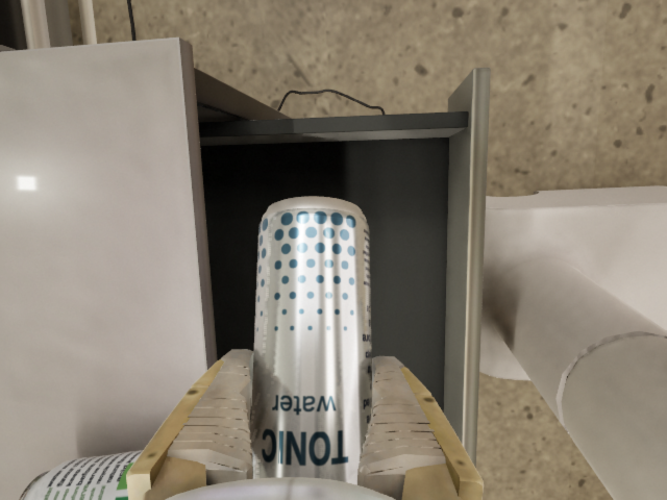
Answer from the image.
Query: Which is at a greater distance from the camera, point (354, 413) or point (428, 176)? Answer in JSON.
Result: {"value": "point (428, 176)"}
Query: Given point (635, 140) and point (571, 388), return the one closer to the camera. Answer in JSON.
Result: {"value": "point (571, 388)"}
Query: i need the depth for point (627, 341)
Use inches. Answer in JSON.
Result: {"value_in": 17.4}
